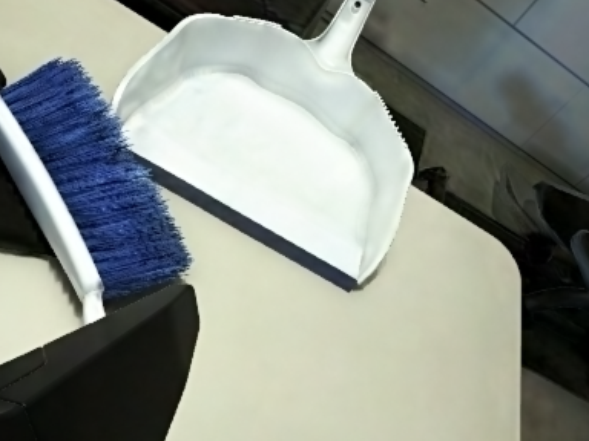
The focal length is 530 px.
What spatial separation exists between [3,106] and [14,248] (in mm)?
88

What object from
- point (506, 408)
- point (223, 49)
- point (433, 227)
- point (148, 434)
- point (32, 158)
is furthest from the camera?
point (433, 227)

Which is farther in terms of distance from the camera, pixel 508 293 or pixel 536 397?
pixel 536 397

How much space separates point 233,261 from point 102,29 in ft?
0.795

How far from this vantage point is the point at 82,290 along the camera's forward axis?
1.067 feet

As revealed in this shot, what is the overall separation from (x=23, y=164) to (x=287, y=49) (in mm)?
277

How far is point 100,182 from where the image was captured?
349 mm

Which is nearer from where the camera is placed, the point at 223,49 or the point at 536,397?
the point at 223,49

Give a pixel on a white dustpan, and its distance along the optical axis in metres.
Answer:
(250,152), 0.489 metres

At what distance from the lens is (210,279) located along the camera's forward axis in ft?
1.310

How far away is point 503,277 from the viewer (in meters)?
0.556

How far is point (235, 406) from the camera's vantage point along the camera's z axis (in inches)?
13.81

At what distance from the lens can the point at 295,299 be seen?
421mm

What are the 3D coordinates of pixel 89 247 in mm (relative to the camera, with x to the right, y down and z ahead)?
(-122, 18, 335)

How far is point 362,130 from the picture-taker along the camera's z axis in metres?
0.549

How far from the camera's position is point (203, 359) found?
36.1 cm

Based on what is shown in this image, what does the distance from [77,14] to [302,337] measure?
339 millimetres

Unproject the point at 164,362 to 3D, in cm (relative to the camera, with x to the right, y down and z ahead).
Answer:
(-2.3, 2.6, 9.5)
